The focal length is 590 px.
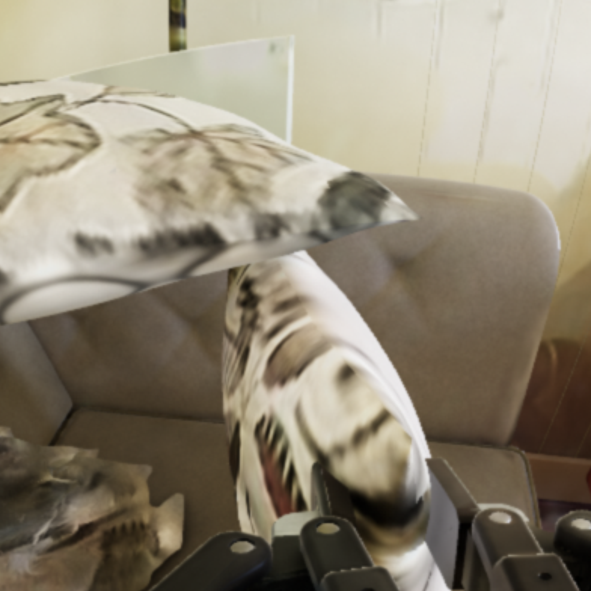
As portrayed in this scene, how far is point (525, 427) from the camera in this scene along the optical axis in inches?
41.37

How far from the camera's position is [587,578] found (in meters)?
0.107

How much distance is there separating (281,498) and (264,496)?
0.85 inches

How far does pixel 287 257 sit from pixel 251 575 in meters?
0.234

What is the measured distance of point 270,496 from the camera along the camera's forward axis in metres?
0.205

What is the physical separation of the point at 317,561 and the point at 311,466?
2.38 inches

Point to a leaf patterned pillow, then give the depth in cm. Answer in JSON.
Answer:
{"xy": [88, 195], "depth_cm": 24.6}

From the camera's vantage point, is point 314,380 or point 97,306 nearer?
point 314,380

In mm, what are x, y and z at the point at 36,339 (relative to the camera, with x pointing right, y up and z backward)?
(-326, -48, -690)

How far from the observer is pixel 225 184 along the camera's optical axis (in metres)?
0.256

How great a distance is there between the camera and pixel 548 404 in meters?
1.015

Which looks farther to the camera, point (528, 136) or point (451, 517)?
point (528, 136)

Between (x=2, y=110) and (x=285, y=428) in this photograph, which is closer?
(x=285, y=428)

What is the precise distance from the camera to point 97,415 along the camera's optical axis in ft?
2.337

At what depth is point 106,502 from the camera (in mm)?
442

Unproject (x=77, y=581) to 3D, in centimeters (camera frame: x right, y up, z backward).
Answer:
(-16.4, -20.8, -37.7)

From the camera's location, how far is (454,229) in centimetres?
57.0

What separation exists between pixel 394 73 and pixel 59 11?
496mm
